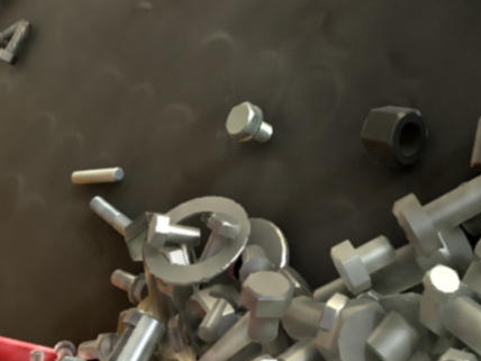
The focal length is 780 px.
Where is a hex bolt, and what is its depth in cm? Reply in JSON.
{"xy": [243, 117], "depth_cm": 21.8}
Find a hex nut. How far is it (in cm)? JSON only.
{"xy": [396, 147], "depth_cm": 17.8}
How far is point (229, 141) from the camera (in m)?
0.238
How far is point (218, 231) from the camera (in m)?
0.189
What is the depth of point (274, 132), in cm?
22.5
